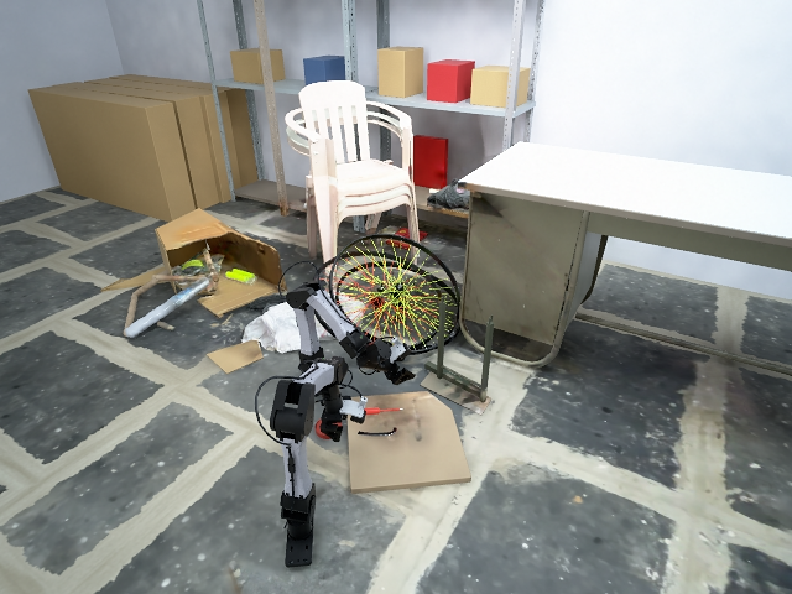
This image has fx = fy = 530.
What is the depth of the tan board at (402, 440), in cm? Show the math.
Real size ≈ 36.5 cm
Edges: (349, 446), (459, 435)
Apparent size = sqrt((459 - 349)^2 + (446 - 435)^2) = 111 px
Distance = focal length * real size / apparent size = 530 * 36.5 / 111 = 174.3 cm
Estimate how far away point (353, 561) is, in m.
1.40
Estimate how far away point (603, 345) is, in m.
2.22
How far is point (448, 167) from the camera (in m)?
3.16
